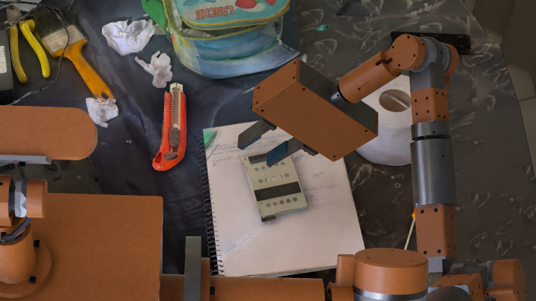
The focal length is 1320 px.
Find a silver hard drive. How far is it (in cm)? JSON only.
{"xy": [287, 198], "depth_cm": 198.3}
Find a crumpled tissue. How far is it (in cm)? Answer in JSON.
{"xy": [133, 35], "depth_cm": 218.6}
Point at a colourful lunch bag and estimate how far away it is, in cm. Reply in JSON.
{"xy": [206, 61], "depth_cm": 211.6}
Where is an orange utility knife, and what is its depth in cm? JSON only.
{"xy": [177, 118], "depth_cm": 209.5}
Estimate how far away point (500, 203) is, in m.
2.06
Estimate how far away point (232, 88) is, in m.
2.16
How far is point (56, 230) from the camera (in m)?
1.25
